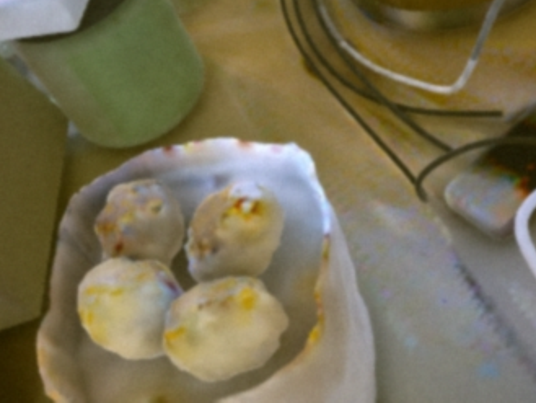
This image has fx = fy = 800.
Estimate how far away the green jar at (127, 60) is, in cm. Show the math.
Real span ≈ 9.0 cm
Endpoints: (57, 104), (183, 27)
Span in pixels = sqrt((183 - 57)^2 + (104 - 27)^2) = 148 px
Depth = focal length * real span / span in pixels = 800 * 9.0 / 148 = 48.6 cm
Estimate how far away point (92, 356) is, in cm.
31.0
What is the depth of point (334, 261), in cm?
29.6
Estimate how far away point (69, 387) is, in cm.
29.3
